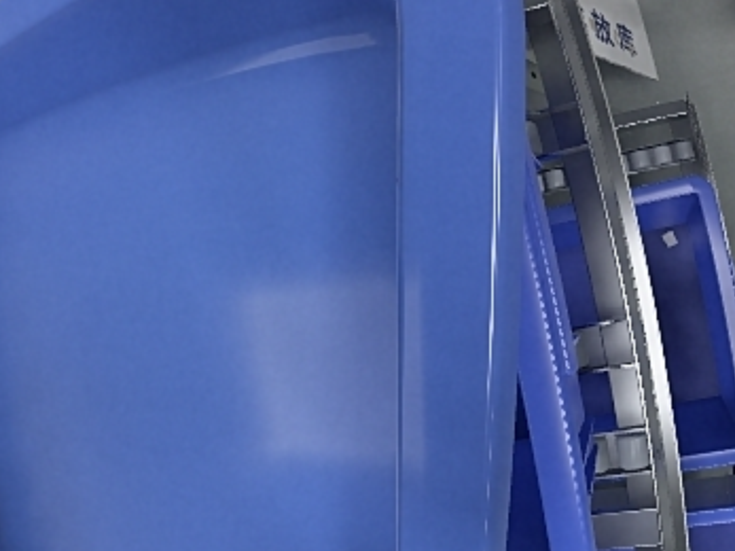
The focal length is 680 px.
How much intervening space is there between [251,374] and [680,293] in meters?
0.93

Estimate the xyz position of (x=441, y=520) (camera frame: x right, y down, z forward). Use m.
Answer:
(0.008, 0.027, 0.072)

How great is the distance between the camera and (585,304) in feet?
3.24

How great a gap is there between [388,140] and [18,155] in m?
0.13

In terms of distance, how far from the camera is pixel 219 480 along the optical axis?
139 millimetres

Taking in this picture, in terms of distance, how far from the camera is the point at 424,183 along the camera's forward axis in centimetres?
6.9

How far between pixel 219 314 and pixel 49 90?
7.3 centimetres

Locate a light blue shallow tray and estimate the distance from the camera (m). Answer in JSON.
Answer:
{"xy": [106, 206], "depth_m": 0.153}

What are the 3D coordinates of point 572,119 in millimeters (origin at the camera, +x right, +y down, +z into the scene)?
(157, -126, 508)

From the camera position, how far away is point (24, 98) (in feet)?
0.51

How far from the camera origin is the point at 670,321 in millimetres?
929

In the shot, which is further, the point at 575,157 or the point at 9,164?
the point at 575,157

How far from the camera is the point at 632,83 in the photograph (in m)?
1.14

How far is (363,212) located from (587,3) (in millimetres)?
1015

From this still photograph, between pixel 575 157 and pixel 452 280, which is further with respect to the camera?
pixel 575 157

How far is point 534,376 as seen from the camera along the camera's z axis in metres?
0.30

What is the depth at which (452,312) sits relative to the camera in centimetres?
6.9
